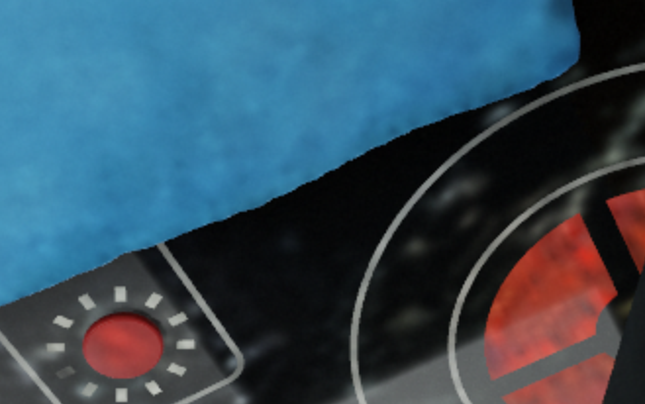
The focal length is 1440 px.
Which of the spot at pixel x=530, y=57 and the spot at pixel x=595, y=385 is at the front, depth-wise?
the spot at pixel x=530, y=57

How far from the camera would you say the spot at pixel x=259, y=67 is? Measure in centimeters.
18 centimeters

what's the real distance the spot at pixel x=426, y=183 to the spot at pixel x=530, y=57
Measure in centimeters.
3 centimeters

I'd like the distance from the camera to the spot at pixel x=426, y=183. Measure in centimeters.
20 centimeters

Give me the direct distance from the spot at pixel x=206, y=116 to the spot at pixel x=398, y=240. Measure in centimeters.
4 centimeters

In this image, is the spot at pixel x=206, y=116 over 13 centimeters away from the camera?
yes

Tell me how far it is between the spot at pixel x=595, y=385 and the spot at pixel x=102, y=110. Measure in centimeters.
9 centimeters

